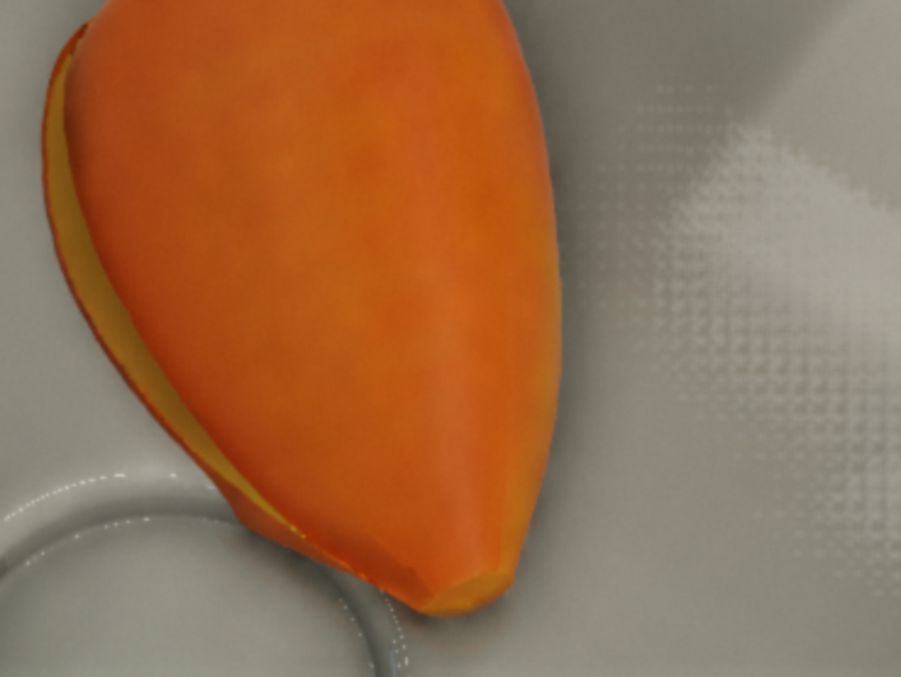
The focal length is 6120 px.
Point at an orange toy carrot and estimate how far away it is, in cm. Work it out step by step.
Position in the image: (313, 133)
Endpoints: (78, 306), (554, 211)
Size in pixels = sqrt((554 - 78)**2 + (306 - 211)**2) = 485 px
Real size ~ 4.3 cm
Distance from the camera = focal length * real size / size in pixels = 6120 * 4.3 / 485 = 54.3 cm
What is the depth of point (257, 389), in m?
0.523
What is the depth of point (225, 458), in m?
0.526
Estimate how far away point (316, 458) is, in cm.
51.9
